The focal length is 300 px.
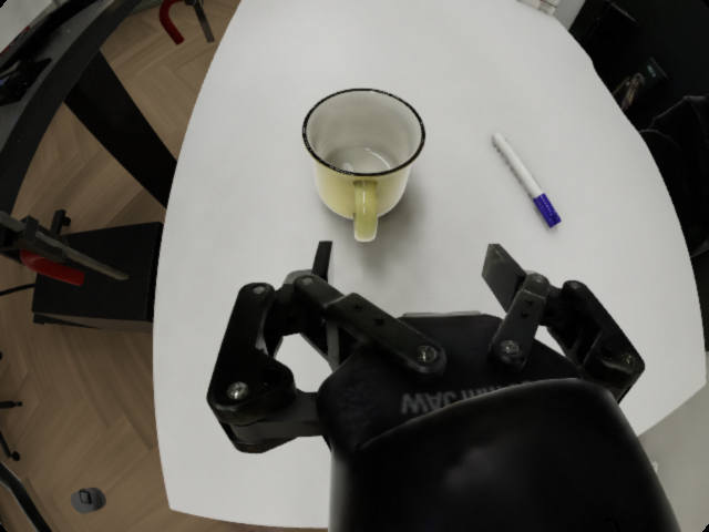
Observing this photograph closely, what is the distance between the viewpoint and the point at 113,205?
1081 millimetres

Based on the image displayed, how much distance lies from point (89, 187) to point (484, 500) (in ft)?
5.997

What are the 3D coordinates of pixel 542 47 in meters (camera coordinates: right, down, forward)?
(0.385, -0.449, 0.419)

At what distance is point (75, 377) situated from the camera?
0.848 meters

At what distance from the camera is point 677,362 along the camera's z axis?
243 millimetres

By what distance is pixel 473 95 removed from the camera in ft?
1.147

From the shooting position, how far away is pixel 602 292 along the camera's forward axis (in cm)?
27.3

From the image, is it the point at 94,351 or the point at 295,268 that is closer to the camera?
the point at 295,268

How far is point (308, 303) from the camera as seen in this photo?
0.352 ft

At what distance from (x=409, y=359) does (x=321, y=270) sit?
6.4 centimetres

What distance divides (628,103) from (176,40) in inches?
46.15

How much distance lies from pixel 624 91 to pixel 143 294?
54.32 inches

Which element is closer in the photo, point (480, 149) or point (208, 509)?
point (208, 509)

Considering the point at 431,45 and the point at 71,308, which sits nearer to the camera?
the point at 431,45

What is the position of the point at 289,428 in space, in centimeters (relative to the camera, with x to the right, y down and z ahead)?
(-1.8, 4.4, 7.2)

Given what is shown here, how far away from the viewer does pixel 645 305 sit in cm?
26.8

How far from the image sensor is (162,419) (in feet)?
0.742

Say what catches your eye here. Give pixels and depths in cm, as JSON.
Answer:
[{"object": "yellow cup", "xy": [370, 134], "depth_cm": 28.1}, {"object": "white pen", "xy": [534, 187], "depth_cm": 29.1}]
